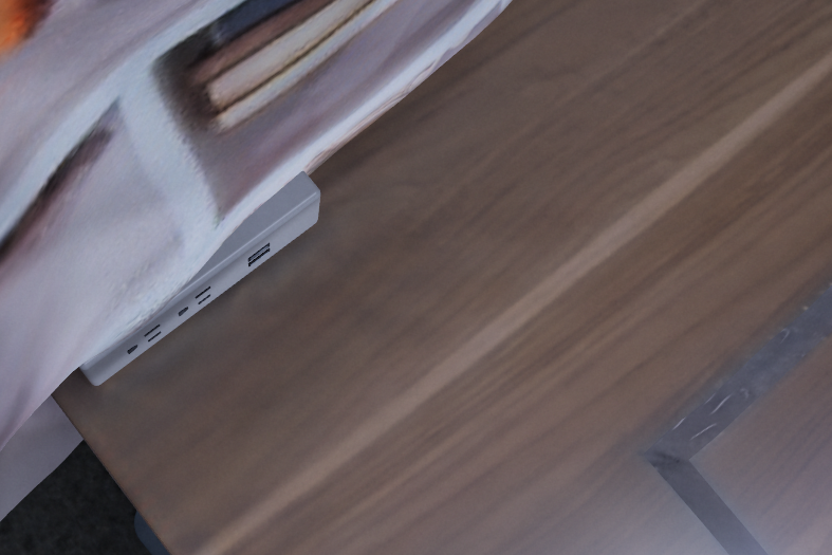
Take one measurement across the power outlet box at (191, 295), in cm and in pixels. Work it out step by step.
True size ≈ 14.1 cm
Endpoints: (89, 382), (319, 188)
Size in pixels = sqrt((319 - 89)^2 + (382 - 188)^2) = 301 px
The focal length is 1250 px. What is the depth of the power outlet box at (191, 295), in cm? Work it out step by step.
Distance = focal length * true size / size in pixels = 1250 * 14.1 / 301 = 58.6 cm
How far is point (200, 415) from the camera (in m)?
0.608
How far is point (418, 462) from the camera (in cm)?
60.9
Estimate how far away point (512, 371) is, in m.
0.624
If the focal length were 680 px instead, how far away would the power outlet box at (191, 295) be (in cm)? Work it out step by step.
Distance = focal length * true size / size in pixels = 680 * 14.1 / 301 = 31.9 cm
